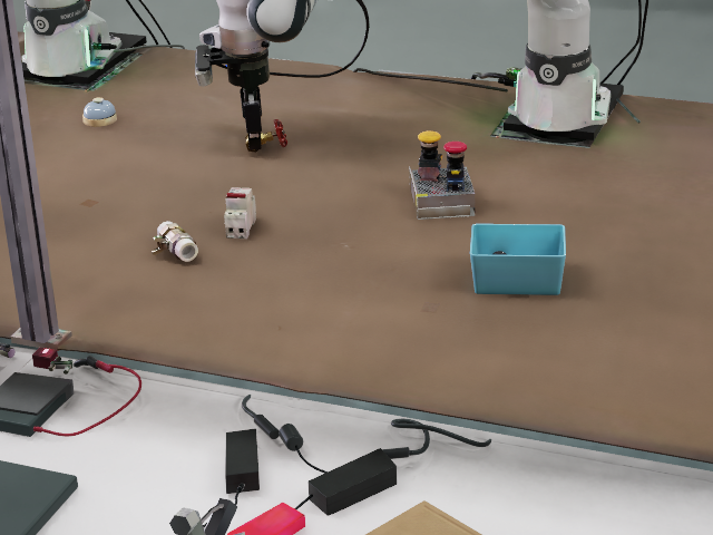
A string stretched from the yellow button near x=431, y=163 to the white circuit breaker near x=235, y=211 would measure 0.34 meters.
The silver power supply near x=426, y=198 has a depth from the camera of 2.74 meters.
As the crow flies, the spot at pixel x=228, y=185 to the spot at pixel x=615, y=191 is 0.67 meters.
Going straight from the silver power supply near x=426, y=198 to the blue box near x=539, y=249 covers 0.25 meters.
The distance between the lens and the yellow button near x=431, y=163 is 2.77 meters.
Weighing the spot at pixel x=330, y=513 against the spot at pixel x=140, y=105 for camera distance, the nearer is the spot at pixel x=330, y=513.
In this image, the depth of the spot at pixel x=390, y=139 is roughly 3.05 meters.
